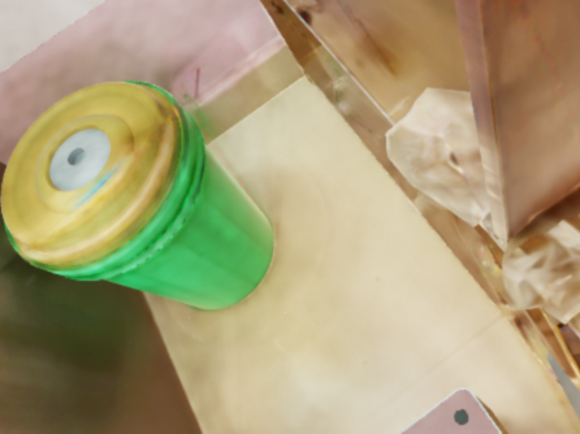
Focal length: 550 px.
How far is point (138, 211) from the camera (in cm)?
63.0
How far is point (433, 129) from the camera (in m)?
0.446
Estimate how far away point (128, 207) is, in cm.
62.2
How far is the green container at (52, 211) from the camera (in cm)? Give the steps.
True size ≈ 24.5 cm
Edge pixels: (17, 245), (166, 96)
Size in pixels = √((166 - 17)² + (245 - 96)²) = 211 px
Distance from the camera = focal length × true size / size in pixels = 550 × 24.5 / 211 = 63.9 cm
